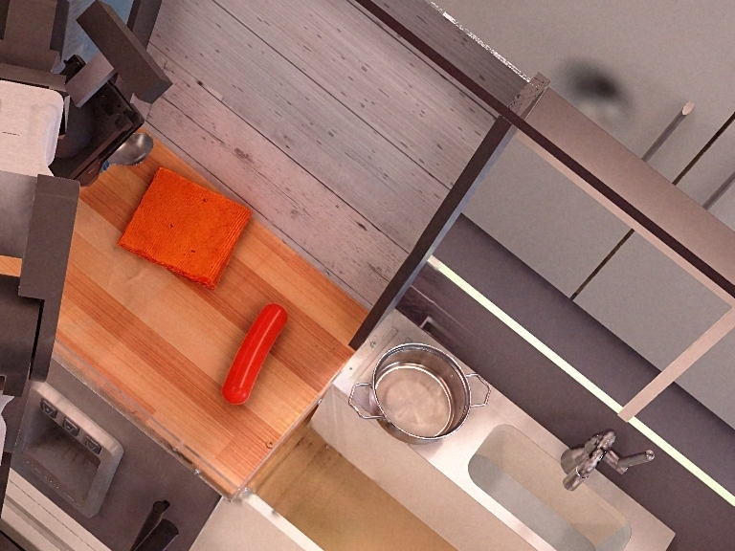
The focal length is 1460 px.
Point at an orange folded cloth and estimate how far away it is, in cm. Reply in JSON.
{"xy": [179, 231], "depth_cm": 140.9}
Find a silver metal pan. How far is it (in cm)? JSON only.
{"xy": [418, 410], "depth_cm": 137.9}
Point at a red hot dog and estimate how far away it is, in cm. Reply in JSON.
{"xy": [267, 319], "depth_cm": 137.2}
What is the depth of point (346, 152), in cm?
130.4
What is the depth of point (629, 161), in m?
1.13
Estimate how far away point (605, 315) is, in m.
2.10
